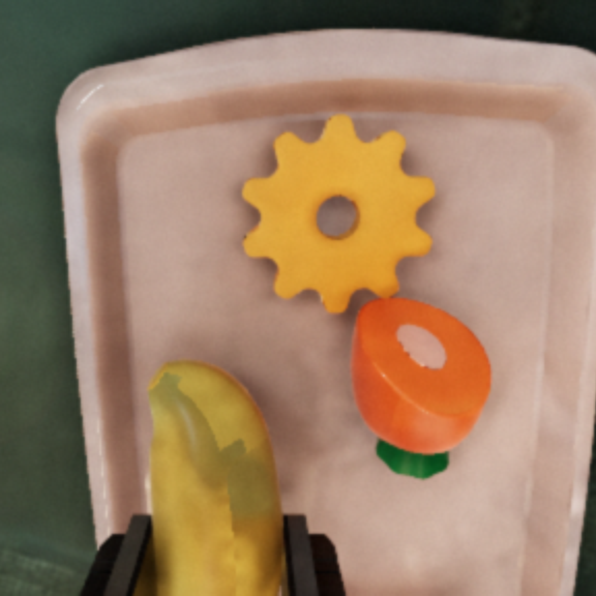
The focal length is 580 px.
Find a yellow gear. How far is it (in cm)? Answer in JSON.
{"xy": [315, 166], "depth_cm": 15.5}
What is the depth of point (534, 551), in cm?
18.8
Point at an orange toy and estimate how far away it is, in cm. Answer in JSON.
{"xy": [441, 388], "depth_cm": 14.3}
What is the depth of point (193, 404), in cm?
13.8
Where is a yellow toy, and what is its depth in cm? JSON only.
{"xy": [224, 487], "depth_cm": 13.7}
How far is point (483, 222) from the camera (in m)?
0.167
